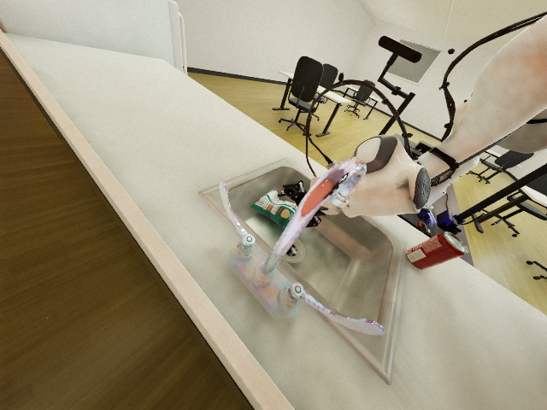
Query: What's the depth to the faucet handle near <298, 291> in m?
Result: About 0.226 m.
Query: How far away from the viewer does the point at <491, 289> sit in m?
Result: The camera is 0.451 m from the point at <491, 289>.
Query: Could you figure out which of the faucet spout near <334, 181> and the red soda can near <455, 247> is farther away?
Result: Looks like the red soda can.
